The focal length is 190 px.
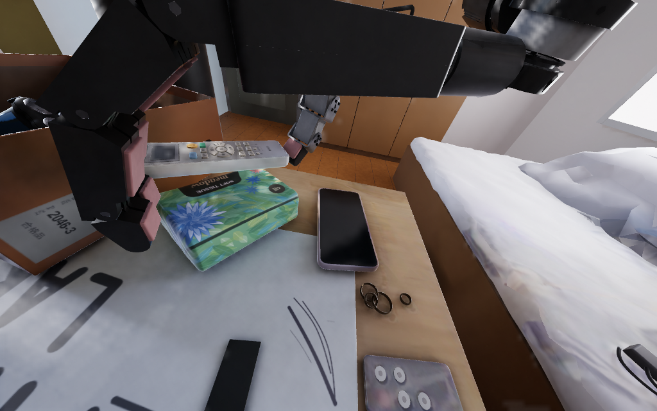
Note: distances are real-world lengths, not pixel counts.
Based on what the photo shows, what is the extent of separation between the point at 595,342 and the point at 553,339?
0.112m

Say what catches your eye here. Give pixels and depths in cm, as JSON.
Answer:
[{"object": "black smartphone", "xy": [334, 251], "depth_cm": 24.7}, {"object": "black strap", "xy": [244, 357], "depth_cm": 16.1}, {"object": "dark interlocked rings", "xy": [365, 301], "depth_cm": 21.2}, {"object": "green tissue pack", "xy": [207, 214], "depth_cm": 20.3}, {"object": "white remote control", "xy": [238, 156], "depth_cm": 20.0}]

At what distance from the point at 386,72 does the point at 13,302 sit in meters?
0.348

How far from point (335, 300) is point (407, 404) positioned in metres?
0.098

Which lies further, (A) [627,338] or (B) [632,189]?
(B) [632,189]

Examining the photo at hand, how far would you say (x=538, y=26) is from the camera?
0.170 metres

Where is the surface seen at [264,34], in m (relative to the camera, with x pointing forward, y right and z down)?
(0.084, -0.028, -0.075)

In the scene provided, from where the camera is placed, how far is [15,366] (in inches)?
5.41

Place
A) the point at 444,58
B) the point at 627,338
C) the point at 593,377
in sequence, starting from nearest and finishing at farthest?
the point at 444,58, the point at 593,377, the point at 627,338

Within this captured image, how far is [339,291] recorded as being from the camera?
22.1 centimetres

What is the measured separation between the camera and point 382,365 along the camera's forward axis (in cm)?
17.4

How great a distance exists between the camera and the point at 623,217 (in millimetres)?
995

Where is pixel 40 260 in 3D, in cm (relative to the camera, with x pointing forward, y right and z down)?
(17.7, -26.8, 5.1)

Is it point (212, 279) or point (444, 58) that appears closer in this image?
point (444, 58)

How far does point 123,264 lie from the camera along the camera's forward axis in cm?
20.2

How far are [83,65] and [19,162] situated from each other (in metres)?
0.166

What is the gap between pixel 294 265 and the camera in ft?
0.773

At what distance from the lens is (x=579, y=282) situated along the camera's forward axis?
0.695 meters
